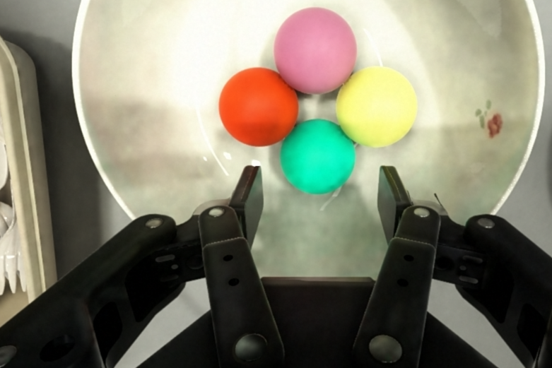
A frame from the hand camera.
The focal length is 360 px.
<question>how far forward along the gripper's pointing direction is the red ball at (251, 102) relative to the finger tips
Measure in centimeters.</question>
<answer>Roughly 0.9 centimeters.</answer>
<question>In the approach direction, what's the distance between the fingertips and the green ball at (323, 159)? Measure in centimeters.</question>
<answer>Around 0.8 centimeters forward.</answer>
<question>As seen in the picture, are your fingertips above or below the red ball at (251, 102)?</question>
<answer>In the picture, the fingertips are below the red ball at (251, 102).</answer>
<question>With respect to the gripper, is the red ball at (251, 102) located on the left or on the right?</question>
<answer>Hmm, left.</answer>
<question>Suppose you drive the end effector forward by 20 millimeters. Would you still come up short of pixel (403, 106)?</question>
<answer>No</answer>
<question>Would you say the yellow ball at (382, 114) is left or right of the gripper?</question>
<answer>Right, that's it.</answer>
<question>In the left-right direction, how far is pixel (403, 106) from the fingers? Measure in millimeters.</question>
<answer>From here, 38 millimeters to the right.</answer>
